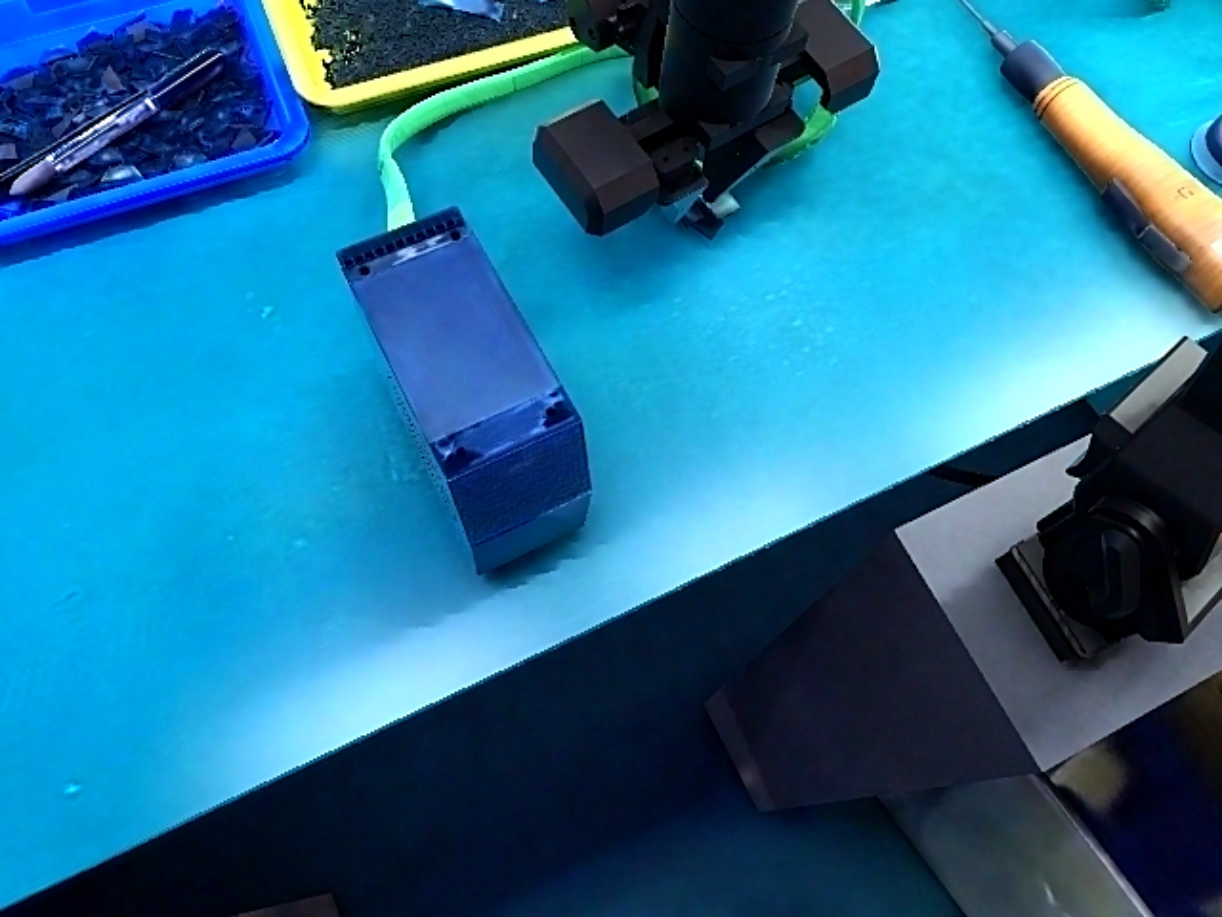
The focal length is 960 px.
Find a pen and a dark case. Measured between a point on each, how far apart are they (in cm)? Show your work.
Pen: pixel (214, 62), depth: about 58.5 cm
Dark case: pixel (453, 362), depth: about 41.7 cm
Offset across the image: about 26.3 cm
Depth offset = 58.5 - 41.7 = 16.8 cm
Total distance = sqrt(offset across the image^2 + depth offset^2) = sqrt(26.3^2 + 16.8^2) = 31.2 cm
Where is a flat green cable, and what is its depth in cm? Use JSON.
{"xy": [495, 83], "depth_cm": 60.5}
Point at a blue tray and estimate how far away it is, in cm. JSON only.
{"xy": [23, 228], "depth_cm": 53.1}
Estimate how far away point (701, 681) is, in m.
1.201
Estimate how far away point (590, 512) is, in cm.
51.7
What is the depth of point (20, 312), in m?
0.542
